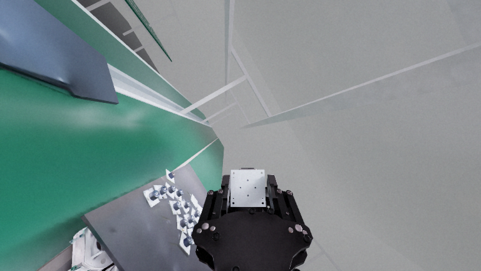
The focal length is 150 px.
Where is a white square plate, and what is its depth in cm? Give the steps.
Pixel: (245, 189)
Edge pixels: (248, 170), (248, 207)
Span in the image = 207 − 170 = 37 px
Actual span ≈ 4.2 cm
Distance = focal length × actual span ÷ span in the image = 150 × 4.2 ÷ 37 = 17.0 cm
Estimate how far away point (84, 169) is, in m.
0.323
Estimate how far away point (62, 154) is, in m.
0.300
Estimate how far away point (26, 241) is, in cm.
19.9
